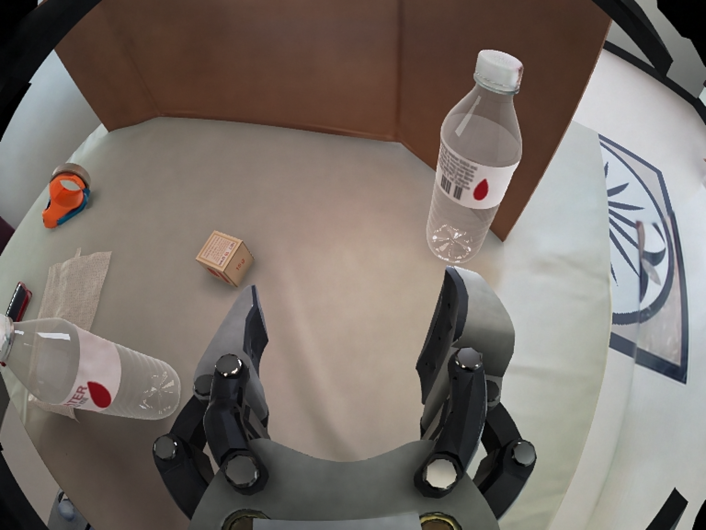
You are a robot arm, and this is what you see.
Query: what is distance of the clear water bottle near (91,374) to the camera
Give it in cm. A rough figure will do. Leave out the unit.
Result: 16
Query: What's the as-the-crow-flies distance from the clear water bottle near (91,374) to the small tan cube box near (230,268)? Give it in cm. A rough figure will do. Leave out the unit.
Result: 19
Query: What distance separates the off-white textured sheet near (76,298) from the camera? Give it in cm. A rough figure will do. Leave out the unit.
Result: 35
